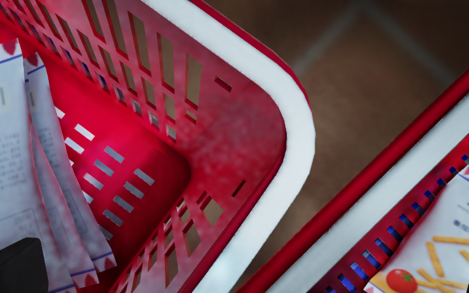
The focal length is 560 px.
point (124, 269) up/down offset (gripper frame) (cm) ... 17 down
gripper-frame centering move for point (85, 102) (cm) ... 12 left, then 8 down
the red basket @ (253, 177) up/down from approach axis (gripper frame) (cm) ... 2 down
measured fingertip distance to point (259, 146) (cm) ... 9
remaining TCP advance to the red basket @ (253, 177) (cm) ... 7
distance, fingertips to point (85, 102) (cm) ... 29
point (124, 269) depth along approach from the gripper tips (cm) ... 19
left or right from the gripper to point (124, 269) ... left
